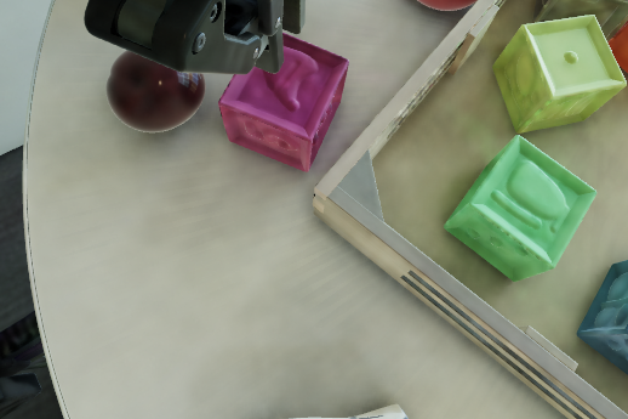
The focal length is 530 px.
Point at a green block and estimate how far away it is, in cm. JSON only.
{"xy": [518, 232], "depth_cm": 27.8}
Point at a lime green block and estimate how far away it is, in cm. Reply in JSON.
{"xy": [570, 83], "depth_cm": 32.4}
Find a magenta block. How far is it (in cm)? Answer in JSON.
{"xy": [301, 89], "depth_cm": 29.8}
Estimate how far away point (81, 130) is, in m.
0.32
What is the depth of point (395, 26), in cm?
38.5
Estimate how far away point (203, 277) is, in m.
0.30
